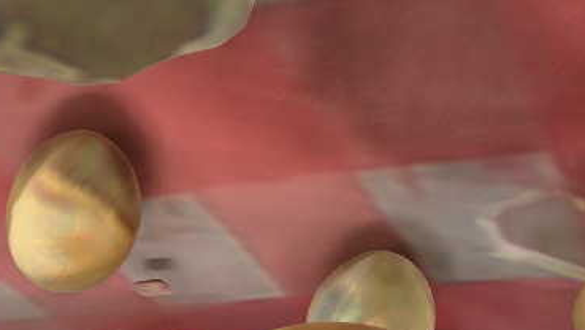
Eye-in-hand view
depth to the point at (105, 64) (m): 0.08
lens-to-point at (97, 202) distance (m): 0.13
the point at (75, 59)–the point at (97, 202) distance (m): 0.05
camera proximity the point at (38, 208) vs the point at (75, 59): point at (75, 59)
